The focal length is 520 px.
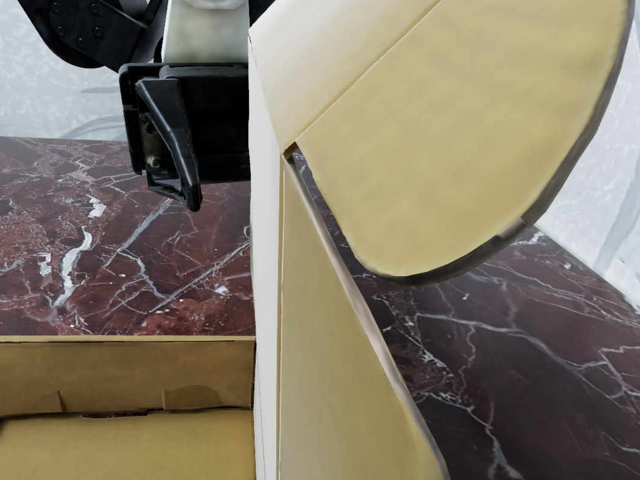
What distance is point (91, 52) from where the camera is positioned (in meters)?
0.345

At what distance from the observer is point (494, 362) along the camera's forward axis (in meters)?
0.360

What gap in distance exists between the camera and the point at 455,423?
305 mm

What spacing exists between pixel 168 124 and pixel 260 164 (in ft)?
0.488

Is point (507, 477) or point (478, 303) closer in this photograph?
point (507, 477)

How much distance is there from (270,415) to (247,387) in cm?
16.4

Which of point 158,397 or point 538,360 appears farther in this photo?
point 538,360

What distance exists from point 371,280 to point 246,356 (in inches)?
7.44

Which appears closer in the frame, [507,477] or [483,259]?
[483,259]

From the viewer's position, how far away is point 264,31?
0.163 m

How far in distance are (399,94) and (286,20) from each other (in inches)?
3.62

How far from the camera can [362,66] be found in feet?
0.246

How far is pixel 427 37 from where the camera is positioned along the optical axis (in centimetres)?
6.7

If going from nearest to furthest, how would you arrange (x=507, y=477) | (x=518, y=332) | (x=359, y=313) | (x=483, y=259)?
(x=483, y=259)
(x=359, y=313)
(x=507, y=477)
(x=518, y=332)

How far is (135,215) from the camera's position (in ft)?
1.650

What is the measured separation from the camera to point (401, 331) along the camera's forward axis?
1.250 ft

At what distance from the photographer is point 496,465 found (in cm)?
28.0

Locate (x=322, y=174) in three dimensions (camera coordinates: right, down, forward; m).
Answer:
(0.000, -0.008, 0.066)

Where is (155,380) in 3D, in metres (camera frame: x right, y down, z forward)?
(-0.087, 0.074, 0.273)

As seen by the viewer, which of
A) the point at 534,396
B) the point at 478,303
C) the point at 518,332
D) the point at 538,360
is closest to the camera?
the point at 534,396

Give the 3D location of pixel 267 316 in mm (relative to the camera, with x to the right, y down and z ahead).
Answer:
(-13, 18, 124)

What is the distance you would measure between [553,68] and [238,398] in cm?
27.3

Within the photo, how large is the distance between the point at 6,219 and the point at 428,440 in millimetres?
508
